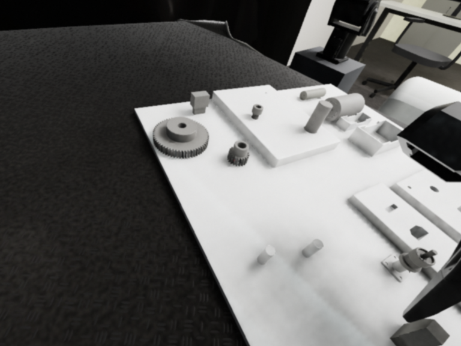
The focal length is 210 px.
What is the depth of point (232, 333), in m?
0.135
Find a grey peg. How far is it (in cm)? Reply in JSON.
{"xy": [311, 127], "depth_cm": 25.9}
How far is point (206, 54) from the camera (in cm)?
44.7
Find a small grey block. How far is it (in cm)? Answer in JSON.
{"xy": [413, 336], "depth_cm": 12.6}
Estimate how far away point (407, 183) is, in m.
0.233
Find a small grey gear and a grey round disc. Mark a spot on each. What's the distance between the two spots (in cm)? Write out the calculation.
Small grey gear: pixel (234, 157), depth ≈ 22.1 cm
Grey round disc: pixel (184, 134), depth ≈ 21.7 cm
Difference across the image ≈ 5.7 cm
Depth difference = 22.1 - 21.7 = 0.4 cm
Straight-line distance = √(difference across the image² + depth difference²) = √(5.7² + 0.4²) = 5.7 cm
